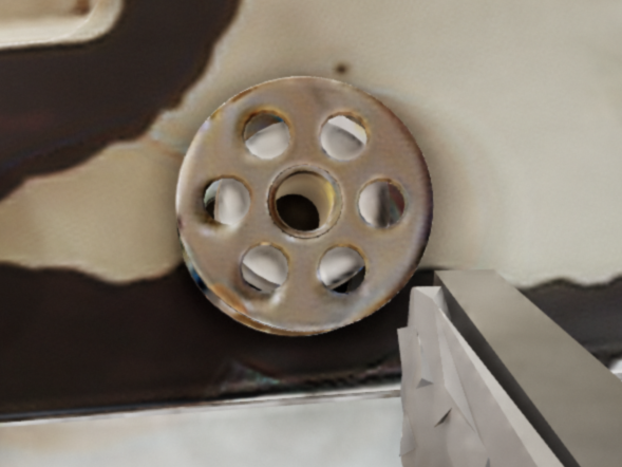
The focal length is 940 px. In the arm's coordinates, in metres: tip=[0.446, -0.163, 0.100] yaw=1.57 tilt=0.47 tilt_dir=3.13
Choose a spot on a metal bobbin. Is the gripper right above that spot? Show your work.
Metal bobbin: at (347, 190)
Spot straight below the gripper: (187, 381)
Error right in the image: about 0.017 m
Error up in the image: about 0.019 m
Image right, in the arm's axes = (cos(yaw), sin(yaw)) = (cos(1.57), sin(1.57)) = (0.001, 1.000)
Image up, in the arm's axes = (-sin(yaw), cos(yaw)) = (-1.000, 0.001)
Move = error right * image right + error up * image up = 0.017 * (0.001, 1.000) + 0.019 * (-1.000, 0.001) = (-0.019, 0.017) m
Goal = tip + move = (0.446, -0.163) + (-0.019, 0.017) = (0.427, -0.146) m
Length of the move = sqrt((-0.019)^2 + 0.017^2) = 0.025 m
Lined up (within 0.02 m)? 0.025 >= 0.02, so no
